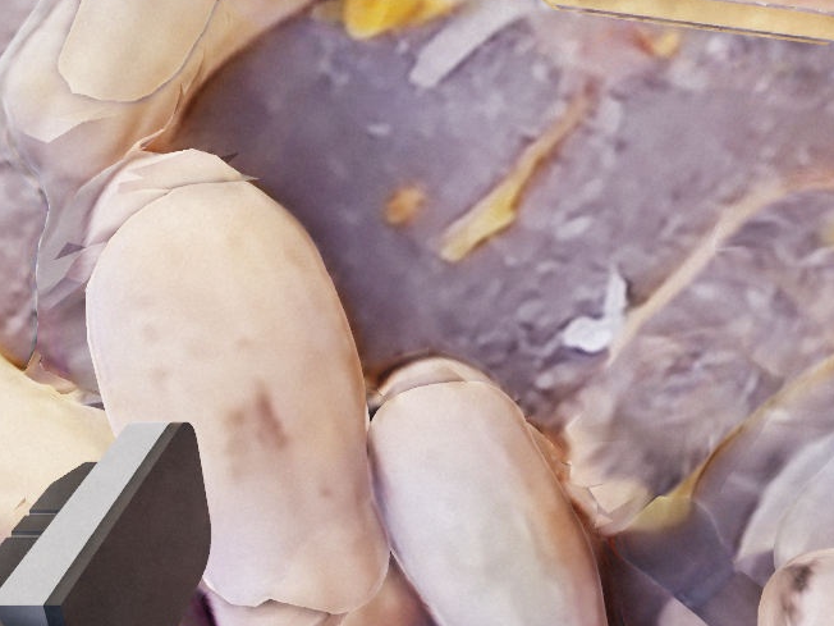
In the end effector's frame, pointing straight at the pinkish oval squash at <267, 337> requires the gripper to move down.
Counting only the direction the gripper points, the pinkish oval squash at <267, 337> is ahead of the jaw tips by 37.1 centimeters.
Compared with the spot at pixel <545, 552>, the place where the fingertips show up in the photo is higher.
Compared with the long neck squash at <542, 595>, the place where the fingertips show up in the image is higher.
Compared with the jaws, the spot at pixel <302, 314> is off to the left.
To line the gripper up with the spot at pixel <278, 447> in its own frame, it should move 13.6 centimeters left and 20.5 centimeters down.
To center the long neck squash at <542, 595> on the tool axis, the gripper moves 1.8 centimeters right and 30.0 centimeters down.
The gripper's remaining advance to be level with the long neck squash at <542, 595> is 33.4 centimeters.
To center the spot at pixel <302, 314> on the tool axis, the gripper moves 12.5 centimeters left and 14.0 centimeters down.
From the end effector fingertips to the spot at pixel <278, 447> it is 42.7 centimeters.
